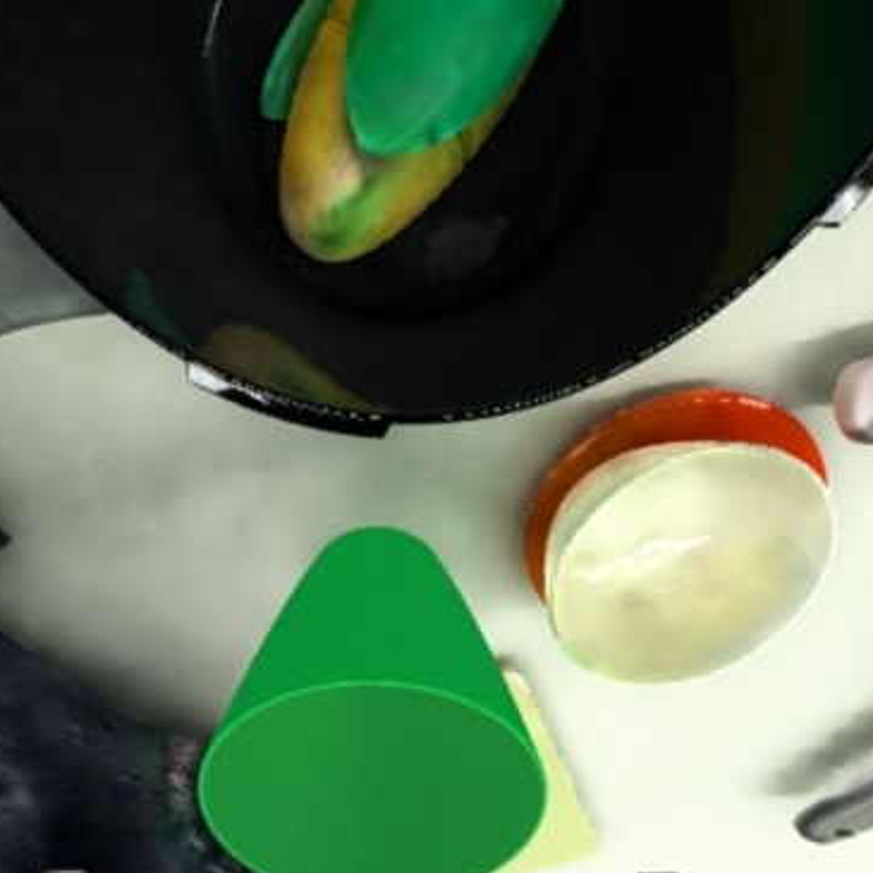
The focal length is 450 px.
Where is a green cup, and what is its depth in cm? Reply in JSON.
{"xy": [395, 790], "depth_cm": 13.6}
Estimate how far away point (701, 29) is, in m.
0.082
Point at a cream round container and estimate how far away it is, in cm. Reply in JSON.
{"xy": [706, 536], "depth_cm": 15.7}
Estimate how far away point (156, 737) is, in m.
0.188
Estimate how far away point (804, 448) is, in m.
0.143
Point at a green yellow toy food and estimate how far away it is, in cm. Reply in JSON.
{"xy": [376, 22], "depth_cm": 7.6}
